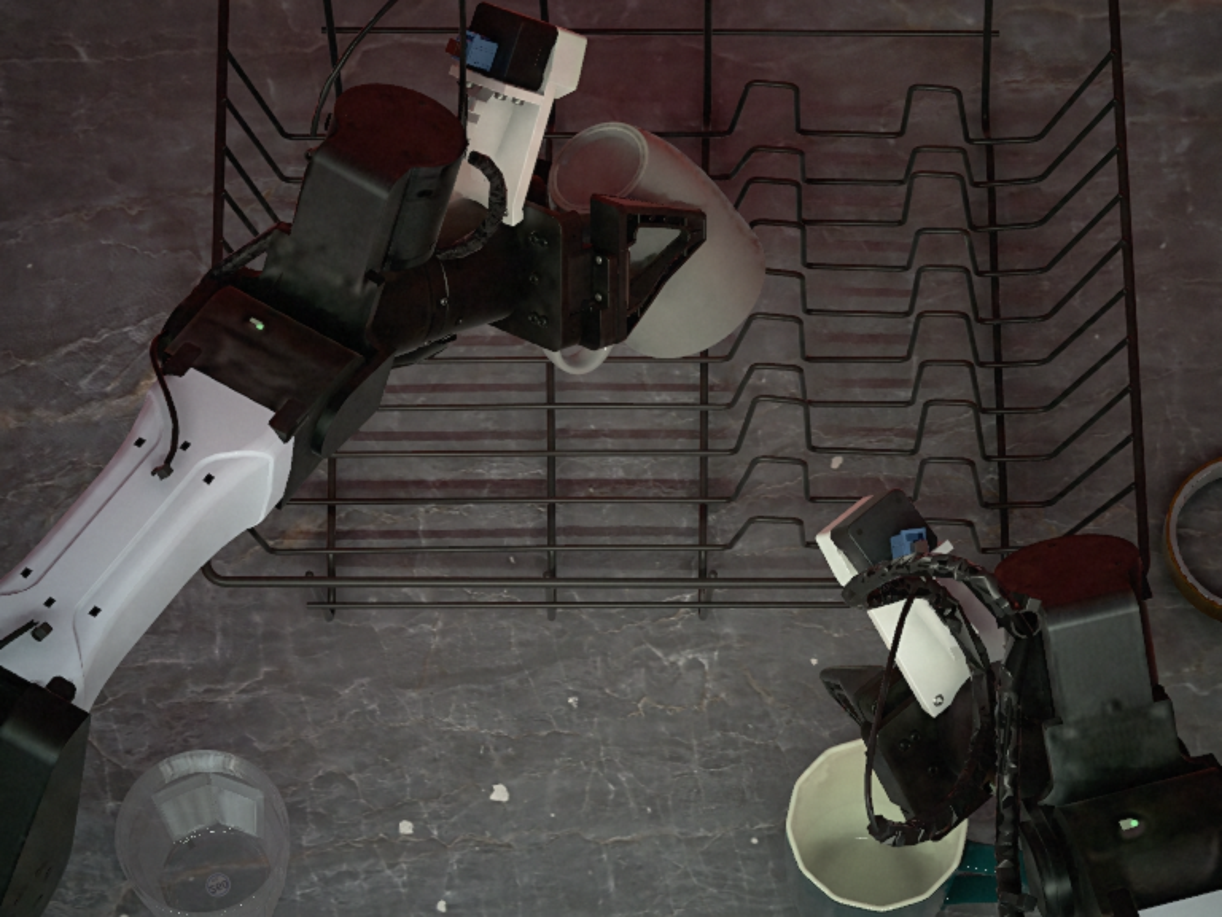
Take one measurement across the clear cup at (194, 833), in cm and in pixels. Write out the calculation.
Real size ≈ 8.3 cm
Endpoints: (114, 833), (289, 833)
Size in the image = 289 - 114 = 175 px
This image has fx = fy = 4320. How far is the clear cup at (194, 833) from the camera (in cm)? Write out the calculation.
Distance = focal length · real size / size in the image = 4320 · 8.3 / 175 = 204.9 cm
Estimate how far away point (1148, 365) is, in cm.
219.6
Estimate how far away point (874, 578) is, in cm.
172.9
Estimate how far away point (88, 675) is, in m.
1.710
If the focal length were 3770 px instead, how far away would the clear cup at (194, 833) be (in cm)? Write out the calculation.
Distance = focal length · real size / size in the image = 3770 · 8.3 / 175 = 178.8 cm
